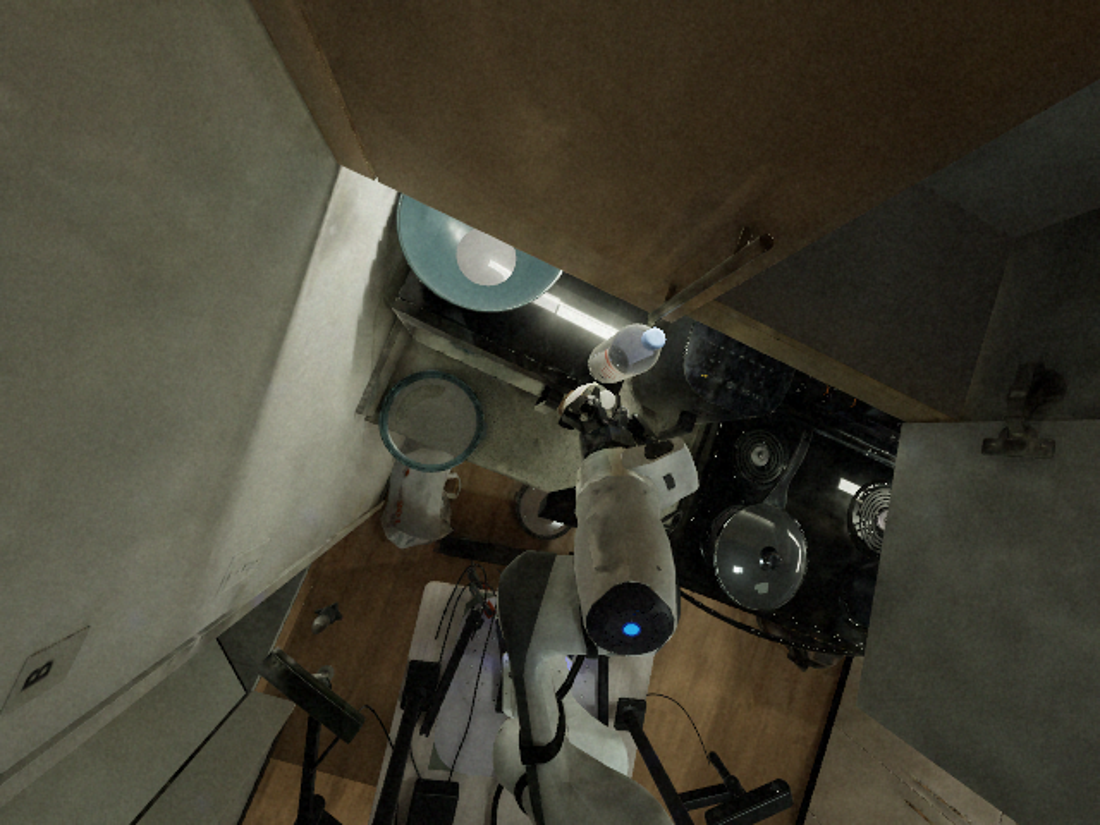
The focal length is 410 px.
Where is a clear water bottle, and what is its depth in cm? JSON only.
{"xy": [624, 363], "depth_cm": 65.7}
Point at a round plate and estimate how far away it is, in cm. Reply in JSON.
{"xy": [454, 433], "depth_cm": 106.3}
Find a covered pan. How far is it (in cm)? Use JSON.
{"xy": [750, 561], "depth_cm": 101.3}
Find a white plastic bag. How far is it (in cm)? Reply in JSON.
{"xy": [427, 502], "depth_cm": 157.0}
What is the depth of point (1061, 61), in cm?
16.5
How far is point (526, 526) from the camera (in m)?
1.932
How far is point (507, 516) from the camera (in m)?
1.924
